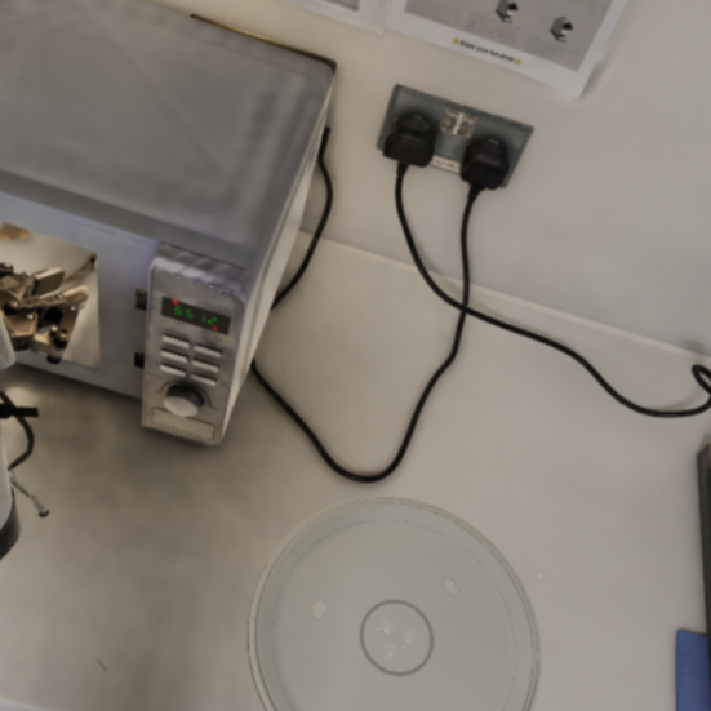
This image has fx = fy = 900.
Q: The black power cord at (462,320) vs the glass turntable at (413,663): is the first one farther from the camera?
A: Yes.
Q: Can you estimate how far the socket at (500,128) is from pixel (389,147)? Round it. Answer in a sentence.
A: Taking depth into account, pixel (389,147) and the socket at (500,128) are 0.11 metres apart.
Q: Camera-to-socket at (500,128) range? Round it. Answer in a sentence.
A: The camera is separated from the socket at (500,128) by 0.89 metres.
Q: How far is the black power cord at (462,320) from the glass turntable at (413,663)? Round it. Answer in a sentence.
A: The distance of the black power cord at (462,320) from the glass turntable at (413,663) is about 0.39 metres.
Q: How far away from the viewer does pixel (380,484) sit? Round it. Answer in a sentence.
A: In this image, the depth of pixel (380,484) is roughly 0.91 metres.
